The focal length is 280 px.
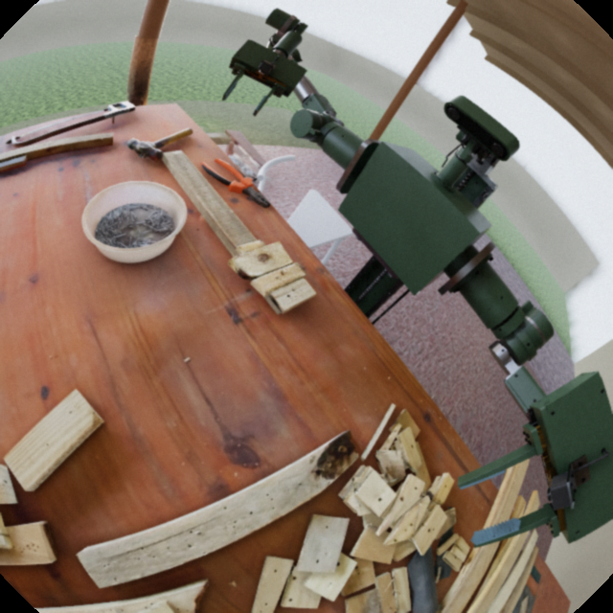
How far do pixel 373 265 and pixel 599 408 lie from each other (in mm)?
837

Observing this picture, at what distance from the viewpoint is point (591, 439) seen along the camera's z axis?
5.18 inches

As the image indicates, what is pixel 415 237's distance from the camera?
1.714ft

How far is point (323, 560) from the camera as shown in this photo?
0.23 m

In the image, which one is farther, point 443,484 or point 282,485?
point 443,484

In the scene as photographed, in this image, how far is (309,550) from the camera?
233 millimetres

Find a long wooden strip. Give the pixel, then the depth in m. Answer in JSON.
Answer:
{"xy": [199, 190], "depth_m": 0.480}

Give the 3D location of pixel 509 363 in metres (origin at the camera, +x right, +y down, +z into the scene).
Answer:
(0.412, 0.116, 0.458)

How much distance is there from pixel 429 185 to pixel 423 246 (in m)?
0.12

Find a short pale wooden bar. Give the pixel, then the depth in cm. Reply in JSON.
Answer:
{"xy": [68, 431], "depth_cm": 19.6}

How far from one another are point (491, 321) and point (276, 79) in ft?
2.21

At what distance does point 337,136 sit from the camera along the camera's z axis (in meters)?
0.60

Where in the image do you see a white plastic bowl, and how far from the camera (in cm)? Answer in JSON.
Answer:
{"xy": [99, 209], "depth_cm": 35.7}

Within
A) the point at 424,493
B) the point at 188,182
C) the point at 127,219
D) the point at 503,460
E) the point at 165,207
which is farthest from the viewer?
the point at 188,182

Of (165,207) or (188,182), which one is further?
(188,182)

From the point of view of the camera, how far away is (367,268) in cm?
93.4

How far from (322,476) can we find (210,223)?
43.1 centimetres

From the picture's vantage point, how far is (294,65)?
45.3 cm

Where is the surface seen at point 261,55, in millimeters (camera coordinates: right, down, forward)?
(-95, -536, 422)

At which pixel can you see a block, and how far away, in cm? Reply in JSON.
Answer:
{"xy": [385, 603], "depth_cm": 21.0}

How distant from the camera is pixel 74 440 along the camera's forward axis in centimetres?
19.5
